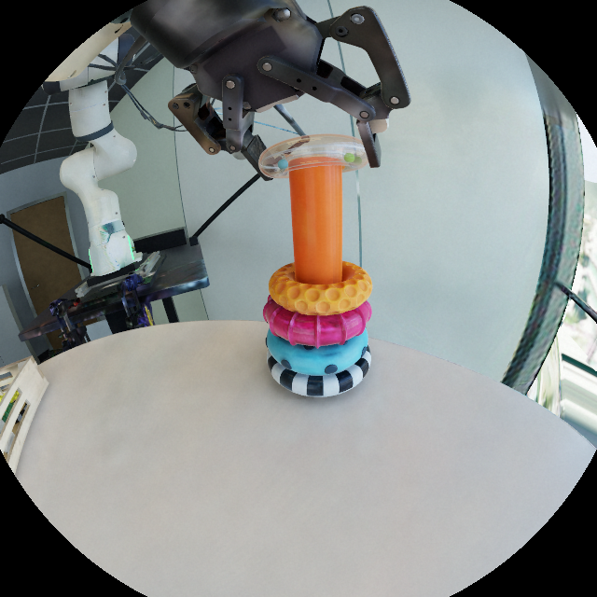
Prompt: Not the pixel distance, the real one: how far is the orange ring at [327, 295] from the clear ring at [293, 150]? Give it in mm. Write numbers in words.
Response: Ninety-seven millimetres

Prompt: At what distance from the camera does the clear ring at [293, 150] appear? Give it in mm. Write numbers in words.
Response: One hundred sixteen millimetres

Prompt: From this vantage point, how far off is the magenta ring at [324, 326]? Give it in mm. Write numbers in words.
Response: One hundred sixty-four millimetres

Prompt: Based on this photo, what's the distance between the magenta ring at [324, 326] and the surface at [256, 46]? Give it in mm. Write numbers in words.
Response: One hundred eighty-two millimetres

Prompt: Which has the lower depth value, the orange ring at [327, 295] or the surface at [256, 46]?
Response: The surface at [256, 46]

